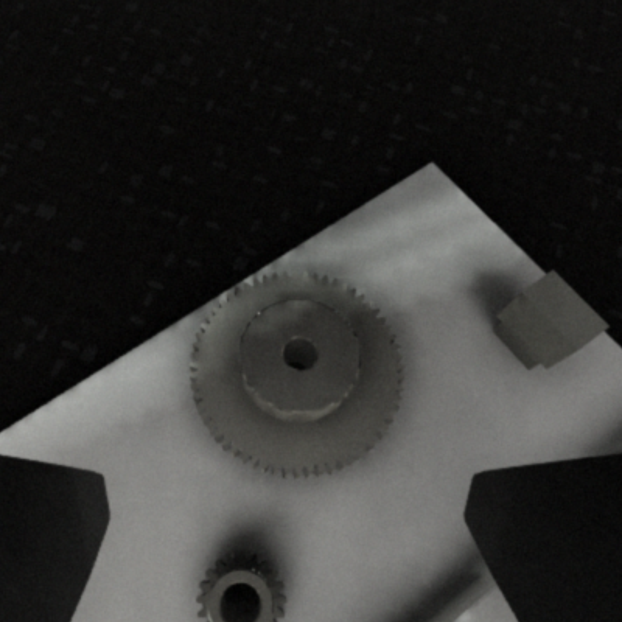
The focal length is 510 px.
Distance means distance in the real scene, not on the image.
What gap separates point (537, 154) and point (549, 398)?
0.332 ft

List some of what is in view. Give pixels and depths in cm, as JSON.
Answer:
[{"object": "large grey gear", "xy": [341, 428], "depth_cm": 14.3}]

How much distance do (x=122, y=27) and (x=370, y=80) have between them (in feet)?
0.348

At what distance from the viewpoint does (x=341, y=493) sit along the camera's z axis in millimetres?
144

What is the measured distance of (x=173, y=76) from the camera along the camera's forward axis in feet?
0.696

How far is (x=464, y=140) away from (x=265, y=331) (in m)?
0.124

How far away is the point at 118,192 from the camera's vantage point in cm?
18.9

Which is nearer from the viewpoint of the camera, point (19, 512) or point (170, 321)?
point (19, 512)

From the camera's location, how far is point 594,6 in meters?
0.253

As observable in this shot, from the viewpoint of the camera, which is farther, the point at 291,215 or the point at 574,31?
the point at 574,31

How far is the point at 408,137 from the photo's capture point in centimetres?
21.3

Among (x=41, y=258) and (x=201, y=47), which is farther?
(x=201, y=47)

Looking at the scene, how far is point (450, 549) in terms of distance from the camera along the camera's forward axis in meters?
0.141

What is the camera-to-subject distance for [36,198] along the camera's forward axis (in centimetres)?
18.4

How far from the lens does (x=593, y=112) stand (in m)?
0.227

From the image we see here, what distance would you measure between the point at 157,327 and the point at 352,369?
0.069 m

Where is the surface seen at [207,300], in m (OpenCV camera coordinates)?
(-0.036, -0.003, 0.174)

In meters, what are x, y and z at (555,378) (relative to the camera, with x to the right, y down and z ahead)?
(0.075, 0.022, 0.167)
